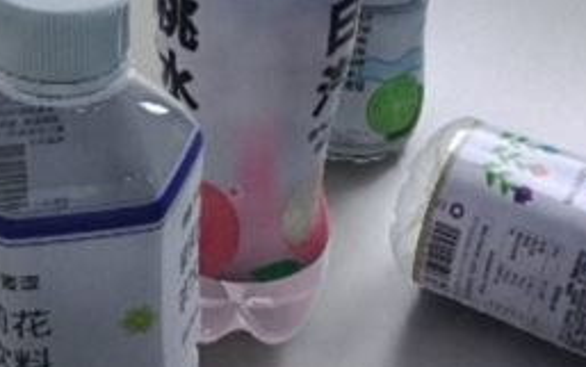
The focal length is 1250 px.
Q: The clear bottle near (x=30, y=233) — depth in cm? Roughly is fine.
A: 27
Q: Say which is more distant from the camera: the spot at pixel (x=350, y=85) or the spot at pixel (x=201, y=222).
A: spot at pixel (x=350, y=85)
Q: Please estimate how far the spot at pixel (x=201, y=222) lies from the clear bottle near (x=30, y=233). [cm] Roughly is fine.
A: 17
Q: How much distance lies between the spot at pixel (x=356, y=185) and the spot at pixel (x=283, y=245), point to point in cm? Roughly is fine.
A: 13
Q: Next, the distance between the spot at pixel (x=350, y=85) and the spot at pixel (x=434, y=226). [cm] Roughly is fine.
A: 10
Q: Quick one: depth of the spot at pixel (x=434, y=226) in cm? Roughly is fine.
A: 47
